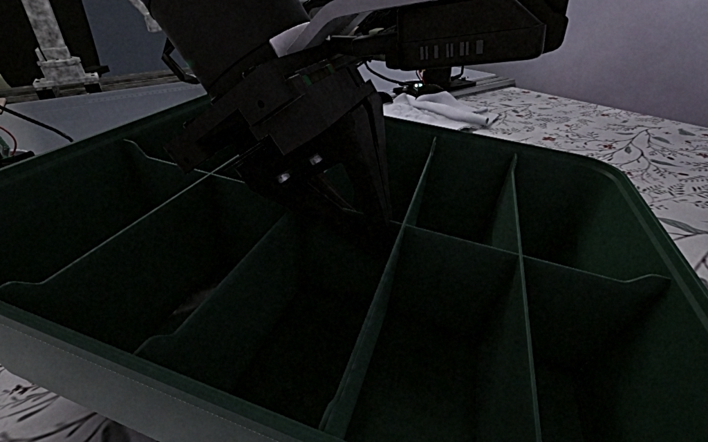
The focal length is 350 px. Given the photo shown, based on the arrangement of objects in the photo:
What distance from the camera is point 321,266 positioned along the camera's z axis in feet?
0.717

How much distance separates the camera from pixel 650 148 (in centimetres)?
49.2

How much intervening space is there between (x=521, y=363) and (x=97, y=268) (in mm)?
174

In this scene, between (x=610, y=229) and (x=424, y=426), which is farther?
(x=610, y=229)

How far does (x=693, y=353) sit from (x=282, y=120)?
173 mm

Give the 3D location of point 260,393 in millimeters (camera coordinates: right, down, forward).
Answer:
(-46, 84, 173)

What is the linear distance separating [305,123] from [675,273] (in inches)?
6.66

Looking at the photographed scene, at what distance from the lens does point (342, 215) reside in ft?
0.617

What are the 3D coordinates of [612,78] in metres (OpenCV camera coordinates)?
(0.513, -0.283, 0.703)

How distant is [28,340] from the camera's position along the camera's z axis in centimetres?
12.2

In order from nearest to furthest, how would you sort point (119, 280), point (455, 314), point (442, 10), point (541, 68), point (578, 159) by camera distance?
point (442, 10), point (119, 280), point (455, 314), point (578, 159), point (541, 68)

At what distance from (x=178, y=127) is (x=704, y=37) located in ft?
2.632

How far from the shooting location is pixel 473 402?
17.9 centimetres

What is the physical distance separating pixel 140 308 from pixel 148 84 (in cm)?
103.8

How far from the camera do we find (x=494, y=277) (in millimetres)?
183

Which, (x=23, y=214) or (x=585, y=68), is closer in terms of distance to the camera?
(x=23, y=214)

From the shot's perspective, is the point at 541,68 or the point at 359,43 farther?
the point at 541,68

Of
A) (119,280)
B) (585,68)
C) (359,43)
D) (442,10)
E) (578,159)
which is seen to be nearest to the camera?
(442,10)

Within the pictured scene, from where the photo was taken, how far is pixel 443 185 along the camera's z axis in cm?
28.4

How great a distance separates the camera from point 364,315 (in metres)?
0.218

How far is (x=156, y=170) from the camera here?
22.0 cm

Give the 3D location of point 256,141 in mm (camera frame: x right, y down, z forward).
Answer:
(-46, -38, 169)

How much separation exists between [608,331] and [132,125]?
11.55 inches
